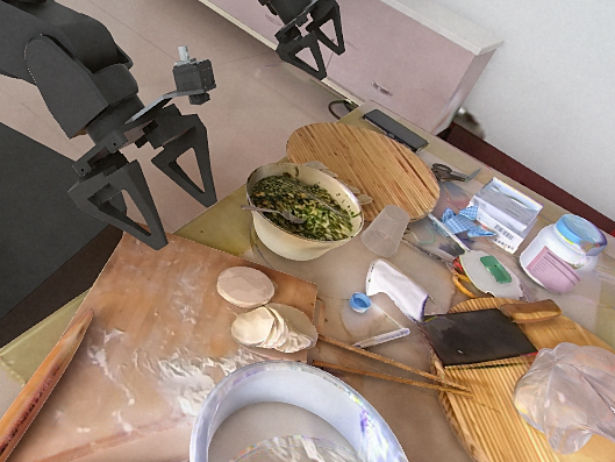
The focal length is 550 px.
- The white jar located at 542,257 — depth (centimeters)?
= 111.7
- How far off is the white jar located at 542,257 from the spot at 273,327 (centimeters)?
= 64.0
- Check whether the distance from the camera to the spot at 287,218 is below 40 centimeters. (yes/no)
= no
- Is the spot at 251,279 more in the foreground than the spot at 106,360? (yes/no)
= no
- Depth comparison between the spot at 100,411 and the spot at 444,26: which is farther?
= spot at 444,26
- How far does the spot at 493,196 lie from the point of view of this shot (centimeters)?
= 122.0
